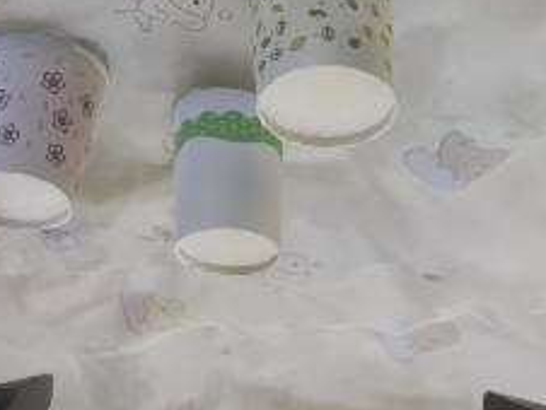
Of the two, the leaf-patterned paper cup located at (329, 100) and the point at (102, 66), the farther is the point at (102, 66).
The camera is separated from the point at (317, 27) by thirty-two centimetres.
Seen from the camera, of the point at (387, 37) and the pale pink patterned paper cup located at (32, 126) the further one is the pale pink patterned paper cup located at (32, 126).
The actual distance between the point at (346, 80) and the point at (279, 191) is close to eleven centimetres.
